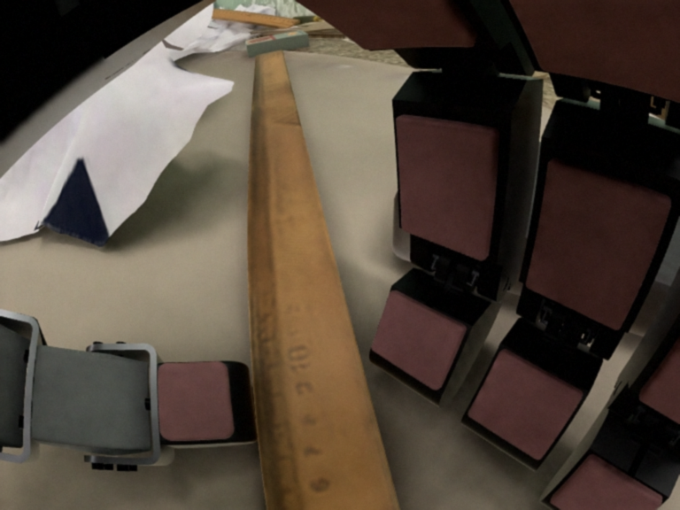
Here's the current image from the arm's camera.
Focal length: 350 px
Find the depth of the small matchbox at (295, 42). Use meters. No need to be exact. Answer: approximately 0.40 m
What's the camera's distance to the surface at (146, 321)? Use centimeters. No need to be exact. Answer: approximately 13 cm
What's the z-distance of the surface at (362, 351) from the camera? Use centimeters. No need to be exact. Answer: approximately 11 cm
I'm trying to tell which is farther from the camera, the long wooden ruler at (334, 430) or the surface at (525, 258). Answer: the long wooden ruler at (334, 430)
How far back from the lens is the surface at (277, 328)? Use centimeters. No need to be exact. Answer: approximately 11 cm
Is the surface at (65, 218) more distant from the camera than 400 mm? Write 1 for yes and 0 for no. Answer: 0
